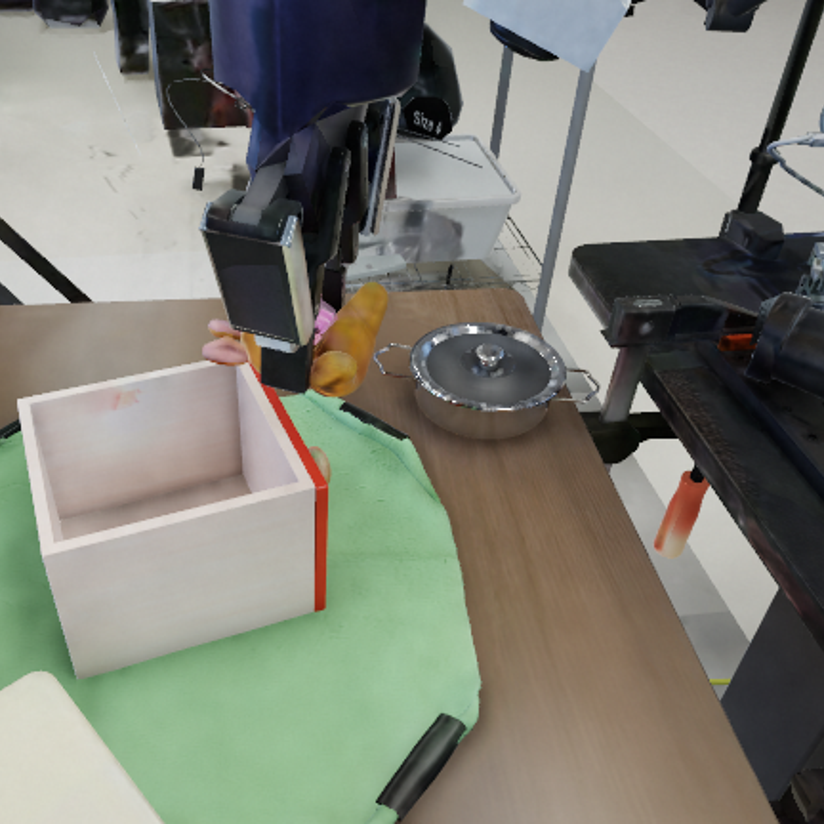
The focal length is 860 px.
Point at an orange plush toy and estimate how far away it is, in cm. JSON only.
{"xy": [340, 361], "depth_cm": 34.7}
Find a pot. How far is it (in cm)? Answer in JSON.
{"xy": [428, 399], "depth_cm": 55.2}
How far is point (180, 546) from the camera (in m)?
0.378
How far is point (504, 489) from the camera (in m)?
0.512
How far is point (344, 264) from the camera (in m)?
0.386
